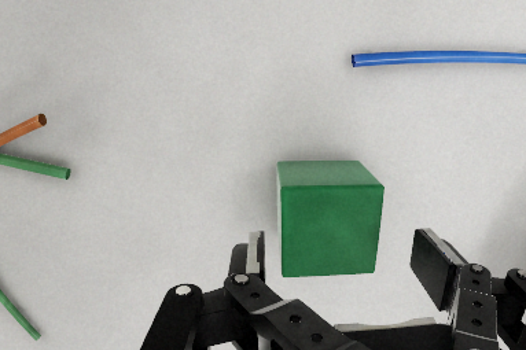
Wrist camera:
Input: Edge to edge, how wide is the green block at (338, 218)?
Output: 51 mm
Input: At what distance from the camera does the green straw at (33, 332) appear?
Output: 250 mm
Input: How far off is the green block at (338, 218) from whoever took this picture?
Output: 170 mm
